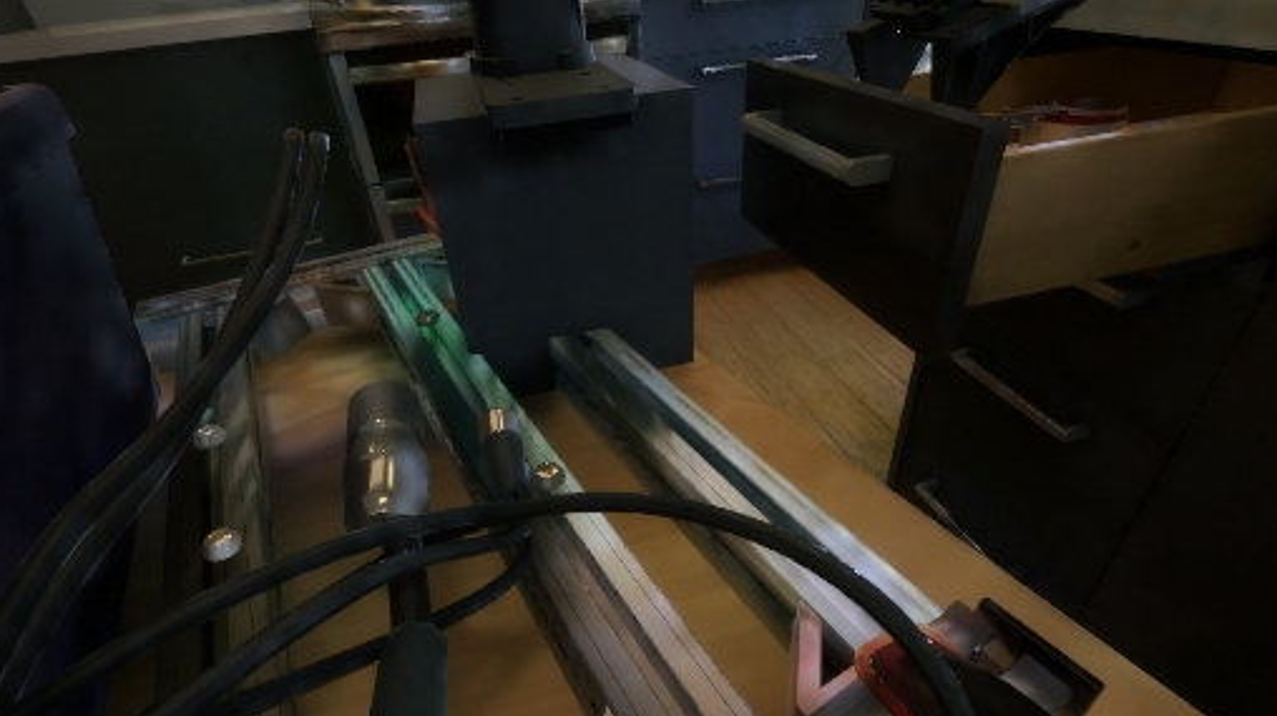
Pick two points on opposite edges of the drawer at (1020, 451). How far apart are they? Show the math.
Physical size ~ 30.8 cm
Edge pixels: (920, 386), (1133, 525)
Size in the image = sqrt((1133 - 920)**2 + (525 - 386)**2) = 254 px
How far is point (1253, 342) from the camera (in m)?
0.490
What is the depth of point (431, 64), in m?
1.424
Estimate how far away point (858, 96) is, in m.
0.448
